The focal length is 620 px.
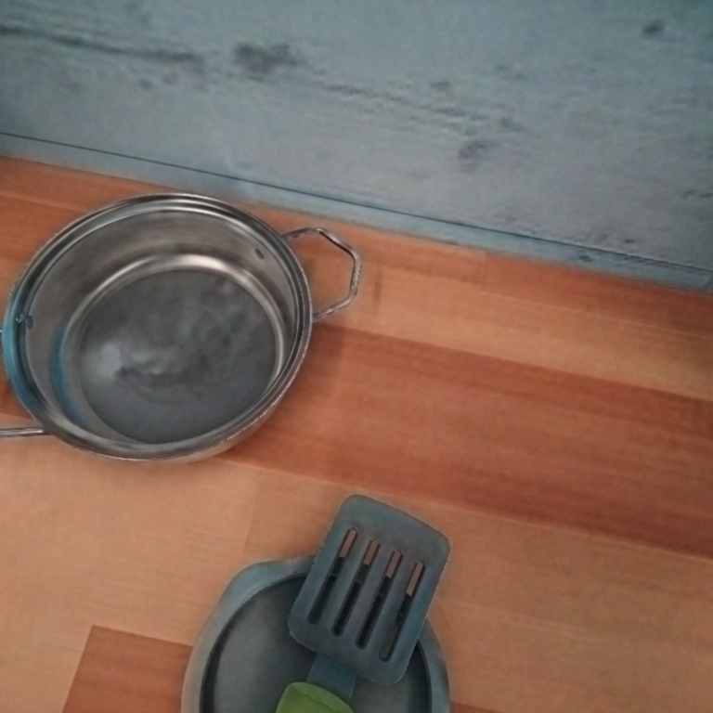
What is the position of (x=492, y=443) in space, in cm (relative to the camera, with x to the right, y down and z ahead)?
(4.9, 3.1, 22.4)

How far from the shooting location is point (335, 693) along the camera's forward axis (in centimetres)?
14.6

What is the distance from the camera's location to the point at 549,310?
249 mm

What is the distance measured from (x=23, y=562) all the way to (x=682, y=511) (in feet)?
0.724

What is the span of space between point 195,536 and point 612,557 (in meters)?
0.139

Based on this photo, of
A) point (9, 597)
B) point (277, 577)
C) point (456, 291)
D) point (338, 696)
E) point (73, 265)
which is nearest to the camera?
point (338, 696)

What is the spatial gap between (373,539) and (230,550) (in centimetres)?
5.7

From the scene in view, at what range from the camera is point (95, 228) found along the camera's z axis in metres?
0.218

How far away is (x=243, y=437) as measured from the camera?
0.693 feet

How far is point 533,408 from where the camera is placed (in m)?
0.230

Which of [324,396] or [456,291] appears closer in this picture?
[324,396]

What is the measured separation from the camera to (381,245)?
10.10 inches

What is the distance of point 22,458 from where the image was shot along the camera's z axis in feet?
0.690

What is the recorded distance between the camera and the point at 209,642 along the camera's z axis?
16.2 centimetres

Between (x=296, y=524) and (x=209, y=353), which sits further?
(x=209, y=353)

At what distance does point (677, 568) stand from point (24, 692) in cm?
20.9

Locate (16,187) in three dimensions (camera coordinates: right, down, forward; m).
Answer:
(-0.140, -0.069, 0.257)
